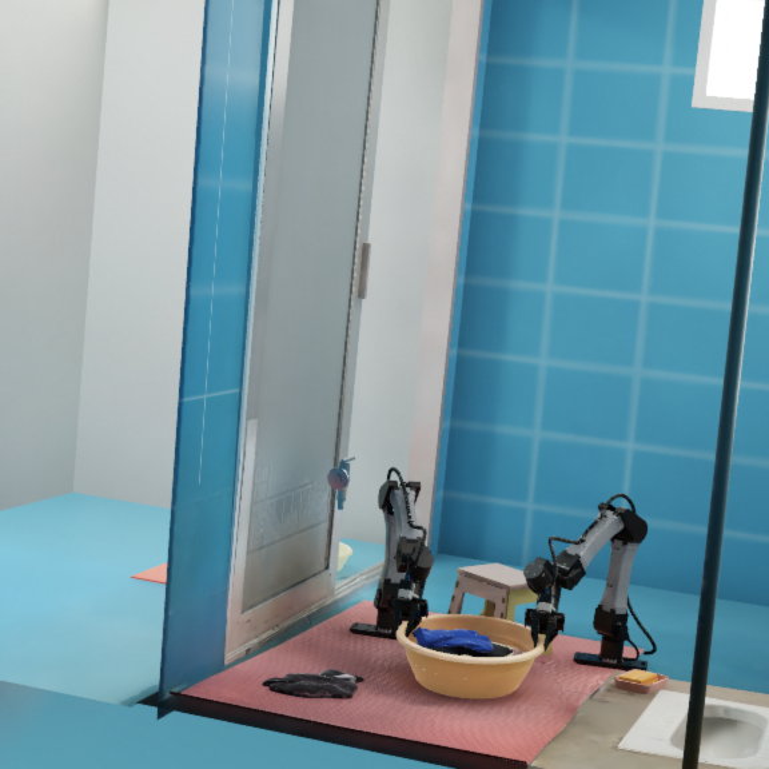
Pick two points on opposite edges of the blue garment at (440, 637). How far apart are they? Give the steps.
True size ≈ 19.9 cm
Edge pixels: (413, 635), (491, 642)
Size in pixels = √((491 − 413)² + (642 − 635)²) = 78 px
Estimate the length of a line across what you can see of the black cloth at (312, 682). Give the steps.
True size ≈ 22.6 cm
Edge pixels: (264, 681), (357, 684)
Size in pixels = √((357 − 264)² + (684 − 681)²) = 93 px
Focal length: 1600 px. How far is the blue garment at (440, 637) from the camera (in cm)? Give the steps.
Distance = focal length × true size ÷ size in pixels = 1600 × 19.9 ÷ 78 = 408.2 cm
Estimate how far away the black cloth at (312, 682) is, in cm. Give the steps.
Distance = focal length × true size ÷ size in pixels = 1600 × 22.6 ÷ 93 = 388.8 cm
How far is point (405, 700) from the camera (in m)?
3.858
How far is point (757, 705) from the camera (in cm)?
397.7
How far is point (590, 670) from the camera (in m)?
4.265
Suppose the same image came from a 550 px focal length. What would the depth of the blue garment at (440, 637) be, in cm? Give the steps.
Distance = focal length × true size ÷ size in pixels = 550 × 19.9 ÷ 78 = 140.3 cm
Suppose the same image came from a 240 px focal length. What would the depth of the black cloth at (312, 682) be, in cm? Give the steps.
Distance = focal length × true size ÷ size in pixels = 240 × 22.6 ÷ 93 = 58.3 cm
